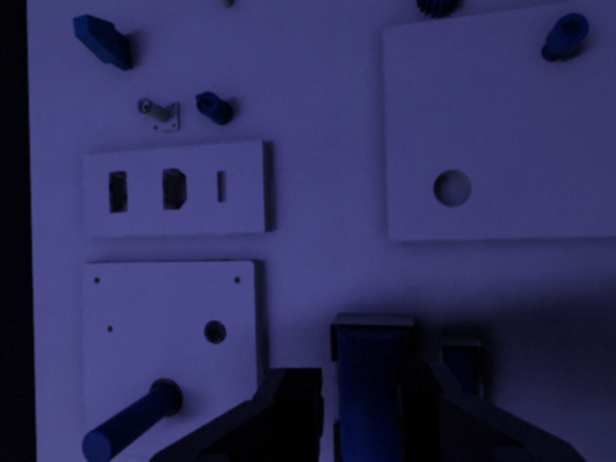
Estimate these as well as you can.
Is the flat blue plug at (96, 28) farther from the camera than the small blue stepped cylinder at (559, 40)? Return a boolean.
True
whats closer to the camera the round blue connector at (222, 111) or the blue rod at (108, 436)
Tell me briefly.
The blue rod.
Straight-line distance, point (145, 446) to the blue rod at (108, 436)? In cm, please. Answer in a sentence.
It comes to 5.6 cm.
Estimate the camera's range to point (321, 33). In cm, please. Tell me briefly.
About 16.4 cm.
